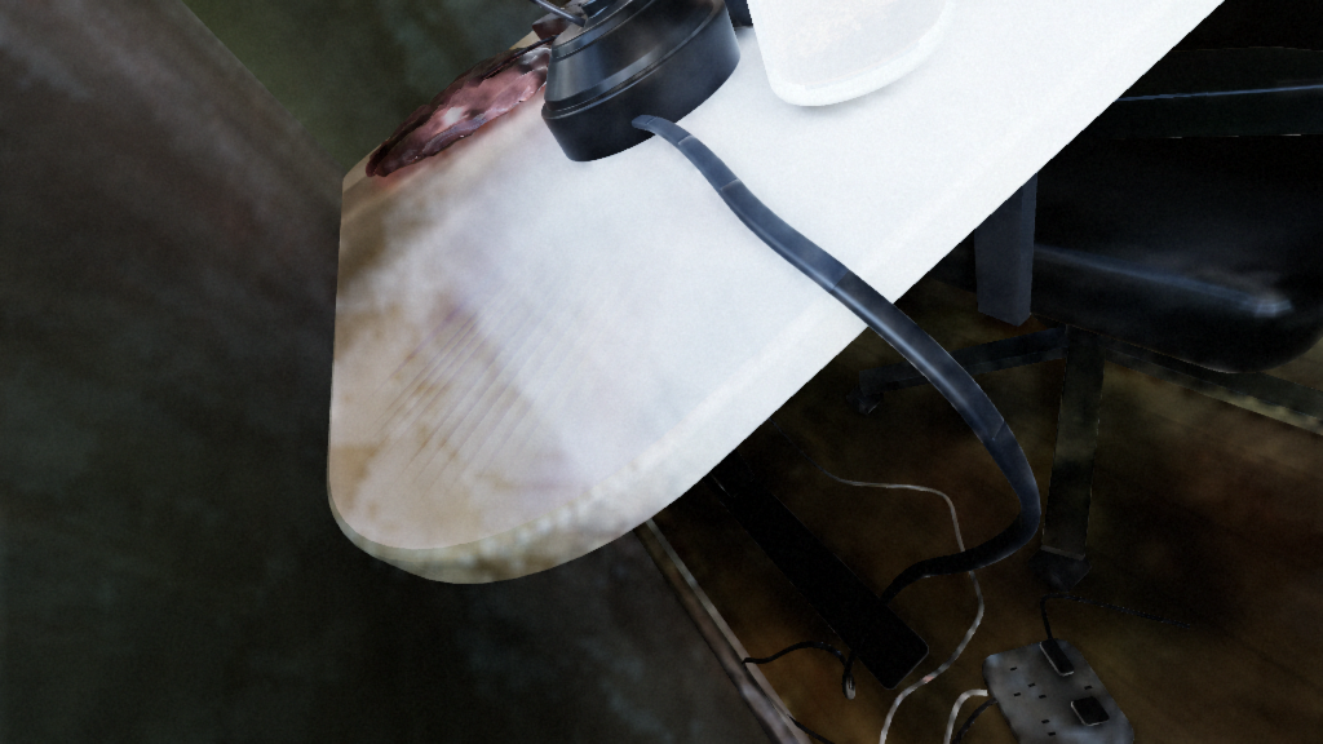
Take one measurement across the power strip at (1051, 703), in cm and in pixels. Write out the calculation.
True size: about 11.1 cm
Opposite edges: (1009, 727), (1099, 678)
Apparent size = sqrt((1099 - 1009)^2 + (727 - 678)^2) = 102 px
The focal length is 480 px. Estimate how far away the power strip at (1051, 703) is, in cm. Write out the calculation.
Depth = focal length * true size / apparent size = 480 * 11.1 / 102 = 52.2 cm
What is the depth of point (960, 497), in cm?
73.5
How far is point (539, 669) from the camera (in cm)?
25.6
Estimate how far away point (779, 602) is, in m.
0.756
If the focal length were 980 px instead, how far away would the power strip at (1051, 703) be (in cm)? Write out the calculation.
Depth = focal length * true size / apparent size = 980 * 11.1 / 102 = 106.6 cm
